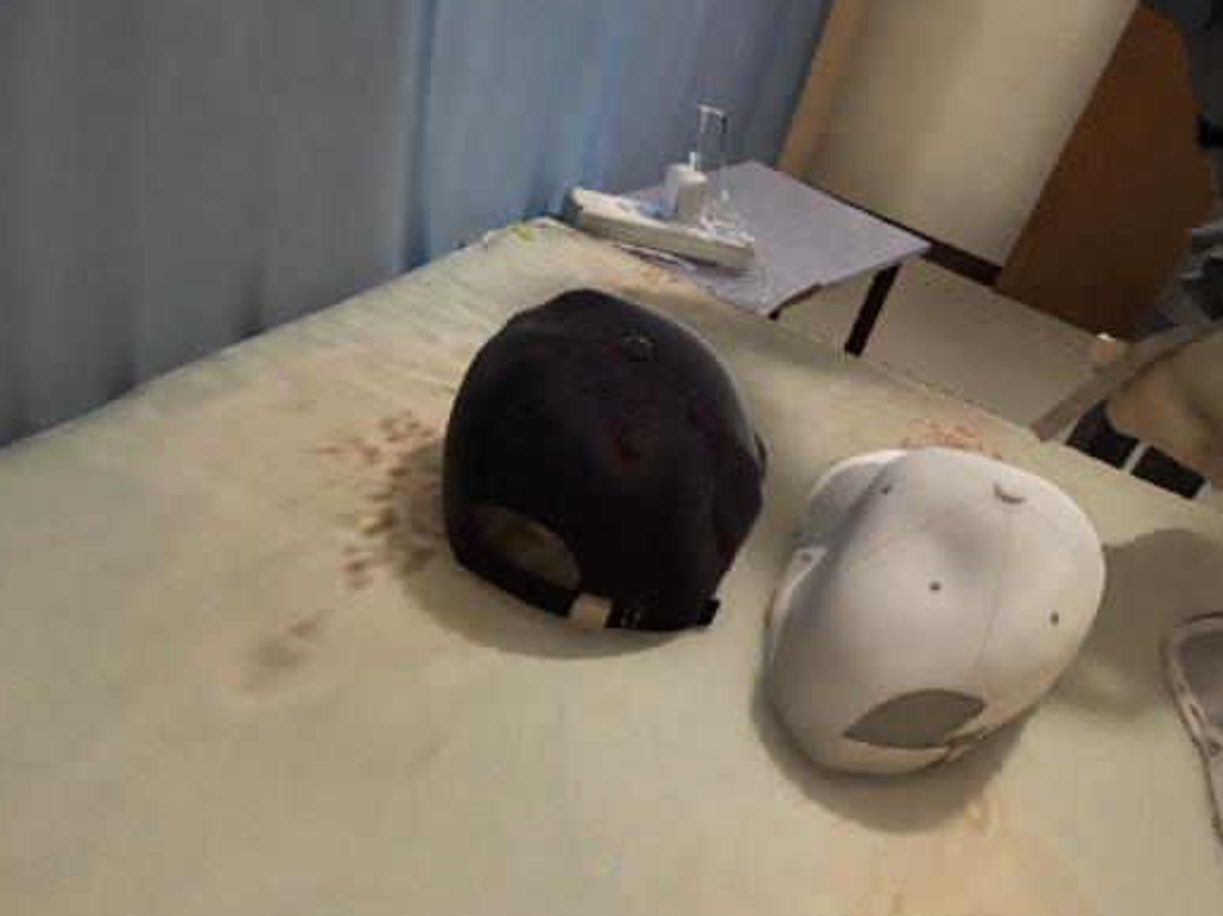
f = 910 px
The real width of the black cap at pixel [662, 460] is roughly 16.1 centimetres.
